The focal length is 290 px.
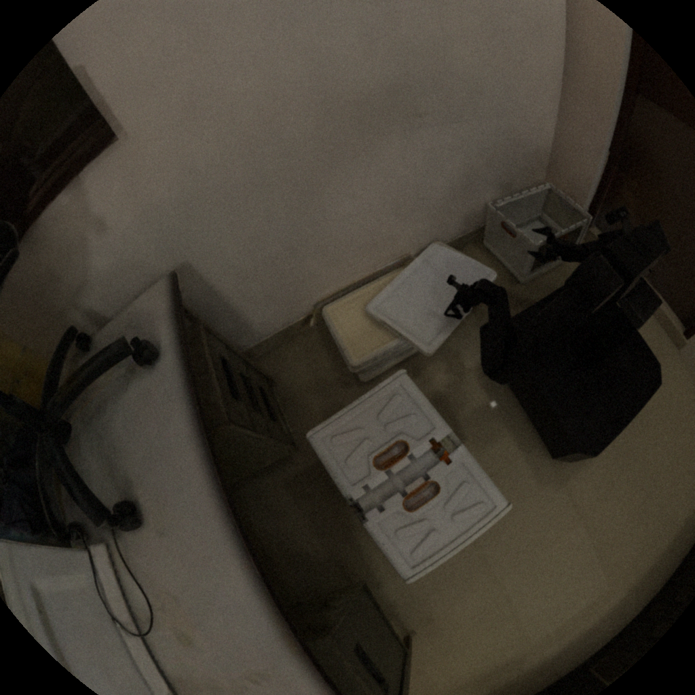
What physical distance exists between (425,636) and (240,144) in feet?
5.98

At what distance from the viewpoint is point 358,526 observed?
1.02 m

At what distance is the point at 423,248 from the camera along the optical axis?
137.4 cm

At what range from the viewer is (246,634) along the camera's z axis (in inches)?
12.41

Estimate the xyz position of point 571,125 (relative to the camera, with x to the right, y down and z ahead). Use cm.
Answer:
(111.8, -110.5, 86.1)

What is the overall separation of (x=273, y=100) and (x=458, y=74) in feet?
2.15

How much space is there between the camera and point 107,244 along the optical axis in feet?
2.18

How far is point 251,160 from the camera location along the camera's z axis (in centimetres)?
71.3

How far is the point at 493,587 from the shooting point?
773 mm

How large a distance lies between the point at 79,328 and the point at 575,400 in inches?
72.48

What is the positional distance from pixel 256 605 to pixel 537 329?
85.7cm

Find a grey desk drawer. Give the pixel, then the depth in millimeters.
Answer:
(232, 389), 840 millimeters

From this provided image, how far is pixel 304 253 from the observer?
1099 millimetres

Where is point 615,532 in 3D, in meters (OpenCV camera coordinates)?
(1.138, 0.786, 0.697)

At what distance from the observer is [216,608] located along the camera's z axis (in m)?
0.34

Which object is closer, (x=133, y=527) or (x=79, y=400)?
(x=133, y=527)

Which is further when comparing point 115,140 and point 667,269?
point 667,269

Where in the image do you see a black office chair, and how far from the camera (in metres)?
[49, 421], 0.406 metres

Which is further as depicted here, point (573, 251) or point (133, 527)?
point (573, 251)
